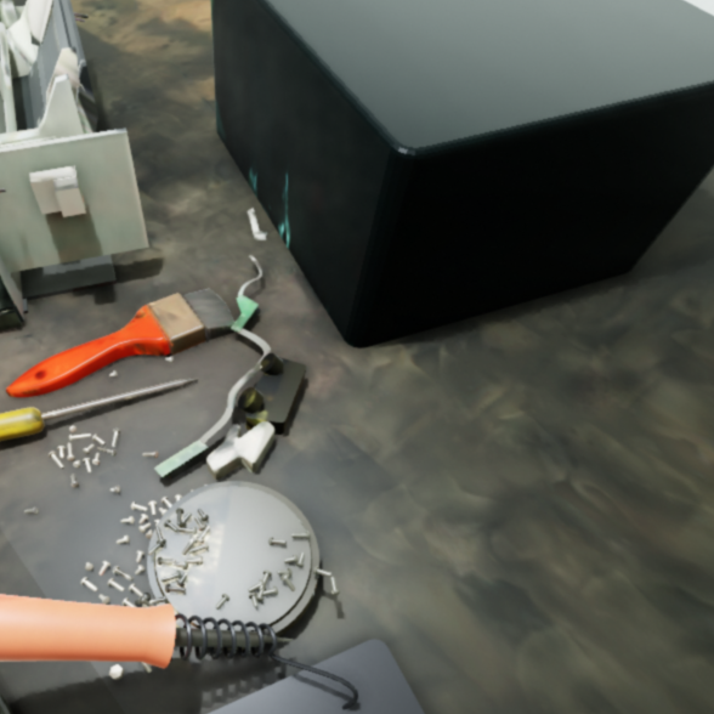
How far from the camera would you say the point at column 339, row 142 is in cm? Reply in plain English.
Roughly 37.7 cm.
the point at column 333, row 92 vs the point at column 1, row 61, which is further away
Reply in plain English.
The farther one is the point at column 1, row 61.
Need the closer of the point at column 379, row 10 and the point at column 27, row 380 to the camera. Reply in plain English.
the point at column 27, row 380
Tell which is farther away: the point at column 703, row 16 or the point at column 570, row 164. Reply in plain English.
Looks like the point at column 703, row 16.
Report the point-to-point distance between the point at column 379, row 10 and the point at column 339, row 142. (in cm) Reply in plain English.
~12.3 cm
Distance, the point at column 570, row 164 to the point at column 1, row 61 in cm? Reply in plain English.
roughly 49.7 cm
